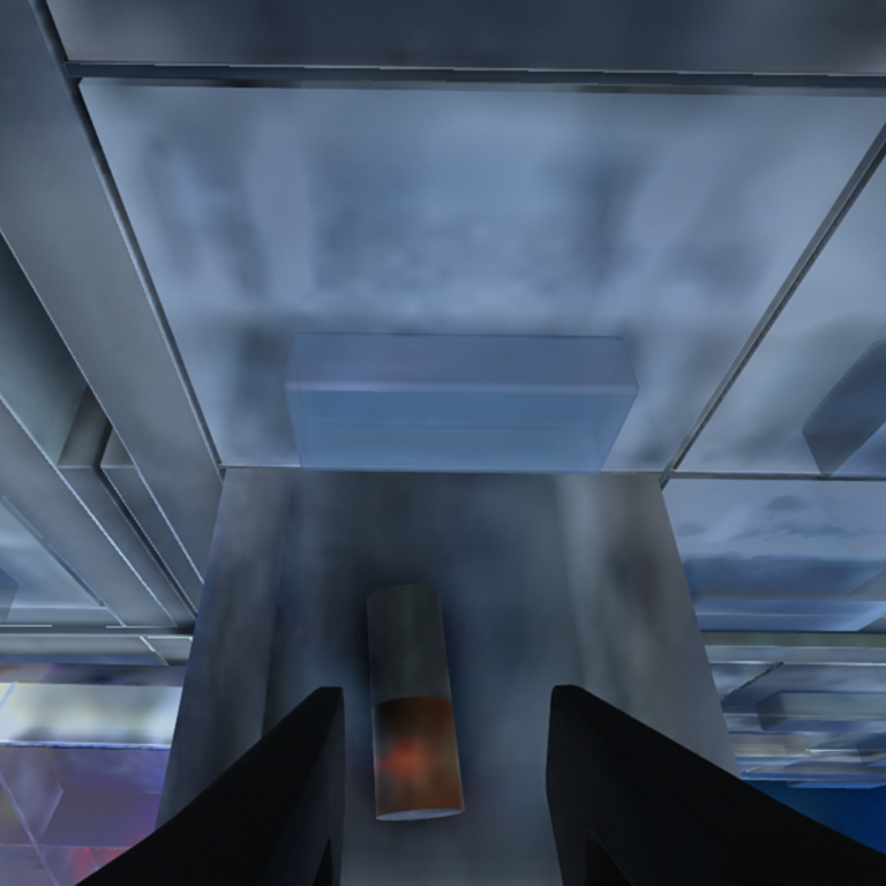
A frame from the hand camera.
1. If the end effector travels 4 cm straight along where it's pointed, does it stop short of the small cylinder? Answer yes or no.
no
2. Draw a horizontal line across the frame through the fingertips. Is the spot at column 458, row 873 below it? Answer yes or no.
yes
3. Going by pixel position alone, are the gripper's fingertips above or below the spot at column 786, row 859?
above
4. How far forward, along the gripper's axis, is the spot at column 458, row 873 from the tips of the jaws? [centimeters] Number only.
2.0
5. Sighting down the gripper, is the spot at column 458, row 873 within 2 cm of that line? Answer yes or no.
no
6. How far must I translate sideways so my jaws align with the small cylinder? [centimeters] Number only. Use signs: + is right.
-0.2
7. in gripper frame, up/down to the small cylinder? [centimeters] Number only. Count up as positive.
-2.4
